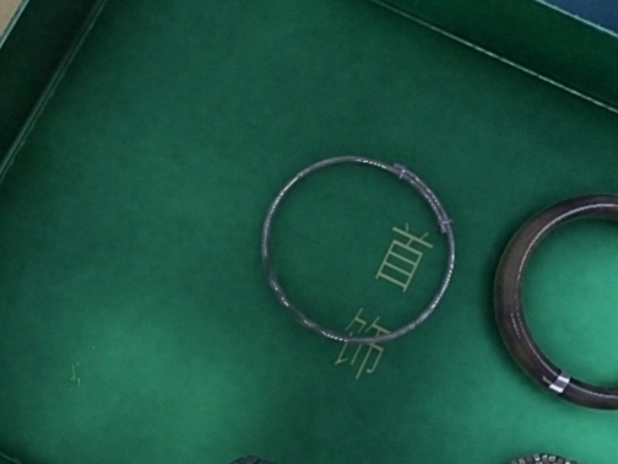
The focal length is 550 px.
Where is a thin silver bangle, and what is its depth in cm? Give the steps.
Pixel: (444, 219)
Edge pixels: (262, 233), (453, 267)
Span in pixels = sqrt((453 - 262)^2 + (267 - 233)^2) = 194 px
Actual span: about 6.9 cm
Depth = focal length * actual span / span in pixels = 550 * 6.9 / 194 = 19.6 cm
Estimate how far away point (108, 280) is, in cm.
20.0
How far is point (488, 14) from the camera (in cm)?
19.5
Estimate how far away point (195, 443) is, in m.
0.19
